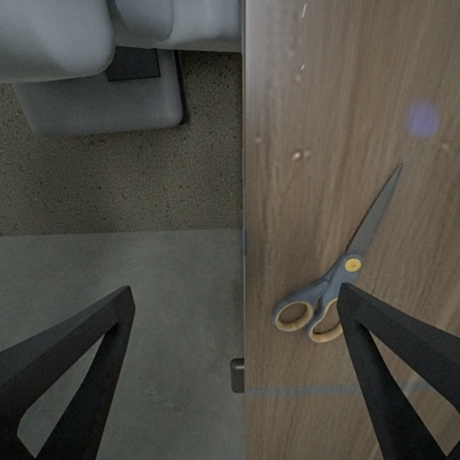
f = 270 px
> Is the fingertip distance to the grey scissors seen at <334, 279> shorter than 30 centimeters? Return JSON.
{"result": true}
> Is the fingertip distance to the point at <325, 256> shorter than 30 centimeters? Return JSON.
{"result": true}
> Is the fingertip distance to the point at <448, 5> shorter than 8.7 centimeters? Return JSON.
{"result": false}
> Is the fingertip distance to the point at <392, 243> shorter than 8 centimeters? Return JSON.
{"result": false}
